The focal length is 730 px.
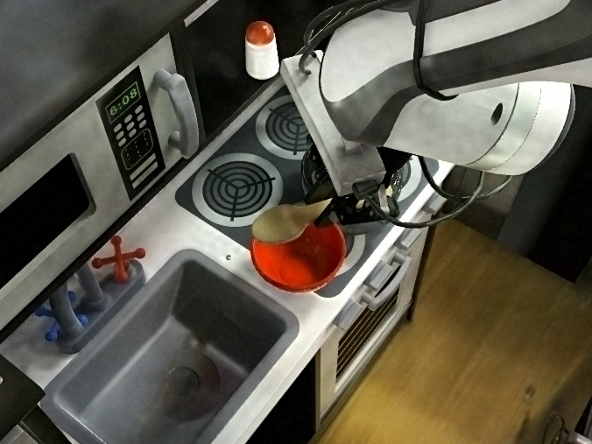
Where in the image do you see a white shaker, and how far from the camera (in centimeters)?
(261, 47), 73.1 centimeters

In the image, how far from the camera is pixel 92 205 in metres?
0.641

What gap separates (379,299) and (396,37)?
60.2 centimetres

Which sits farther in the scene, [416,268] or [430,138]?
[416,268]

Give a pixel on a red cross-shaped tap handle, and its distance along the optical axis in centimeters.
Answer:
(121, 275), 80.9 centimeters

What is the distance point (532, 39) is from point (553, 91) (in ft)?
0.522

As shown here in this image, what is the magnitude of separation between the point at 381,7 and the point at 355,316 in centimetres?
51.6

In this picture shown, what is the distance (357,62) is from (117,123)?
0.771ft

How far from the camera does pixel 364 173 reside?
581mm

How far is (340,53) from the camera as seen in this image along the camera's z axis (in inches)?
18.70

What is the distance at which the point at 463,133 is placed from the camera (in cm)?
48.1

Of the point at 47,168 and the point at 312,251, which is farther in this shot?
the point at 312,251

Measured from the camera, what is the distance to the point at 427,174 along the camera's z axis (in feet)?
2.075

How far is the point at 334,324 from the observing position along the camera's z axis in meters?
0.907

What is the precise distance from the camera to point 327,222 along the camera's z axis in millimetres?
774

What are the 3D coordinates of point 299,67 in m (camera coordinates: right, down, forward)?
(0.003, -0.121, 0.575)

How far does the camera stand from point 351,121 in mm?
475

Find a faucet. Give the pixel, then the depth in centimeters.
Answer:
(69, 320), 70.3 centimeters

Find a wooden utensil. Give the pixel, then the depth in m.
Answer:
(282, 222), 0.777 m

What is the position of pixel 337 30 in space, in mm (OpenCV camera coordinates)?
(28, -128, 491)

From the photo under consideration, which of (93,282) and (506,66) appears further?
(93,282)
